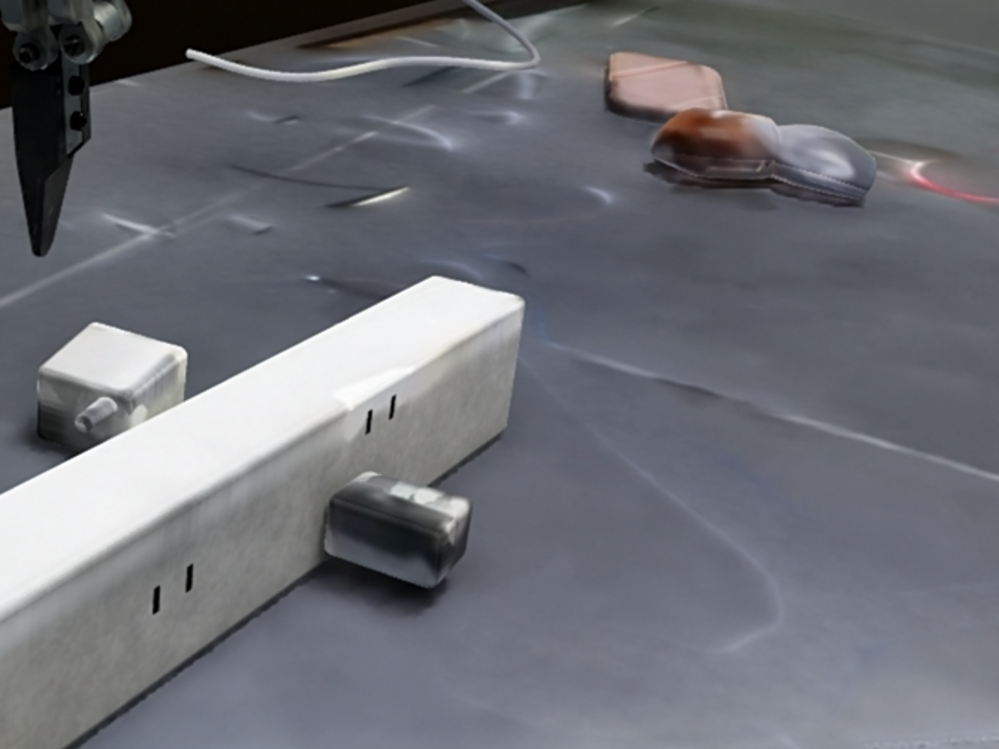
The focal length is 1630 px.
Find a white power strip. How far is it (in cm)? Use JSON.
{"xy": [343, 447], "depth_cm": 45.3}
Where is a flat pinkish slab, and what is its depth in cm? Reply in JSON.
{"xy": [636, 72], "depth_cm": 101.0}
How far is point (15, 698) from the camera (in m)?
0.353
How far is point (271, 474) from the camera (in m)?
0.422
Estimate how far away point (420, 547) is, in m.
0.447
